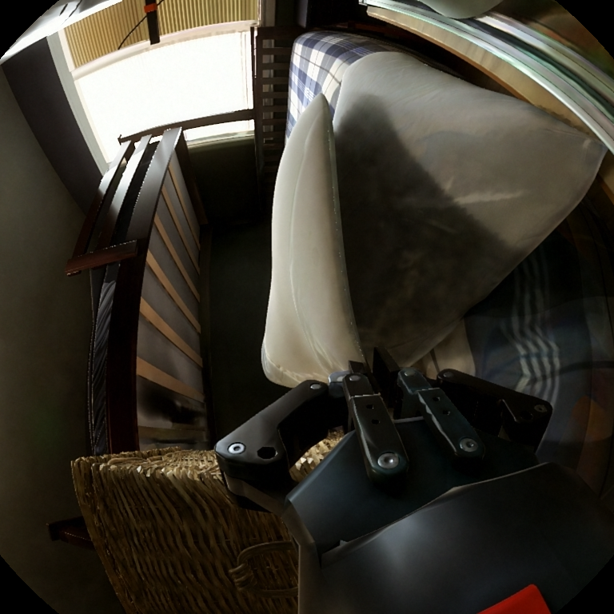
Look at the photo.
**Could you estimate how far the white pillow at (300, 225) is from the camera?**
It's about 7.8 inches away.

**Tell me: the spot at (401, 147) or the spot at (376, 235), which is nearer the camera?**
The spot at (401, 147) is nearer the lens.

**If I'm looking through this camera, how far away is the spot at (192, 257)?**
71.2 inches from the camera.

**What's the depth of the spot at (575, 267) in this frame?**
Somewhere near 6.8 inches.

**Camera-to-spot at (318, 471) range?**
Close to 2.7 inches.

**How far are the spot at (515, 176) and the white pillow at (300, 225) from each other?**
Roughly 6.4 inches.

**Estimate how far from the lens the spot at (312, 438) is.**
Close to 4.4 inches.

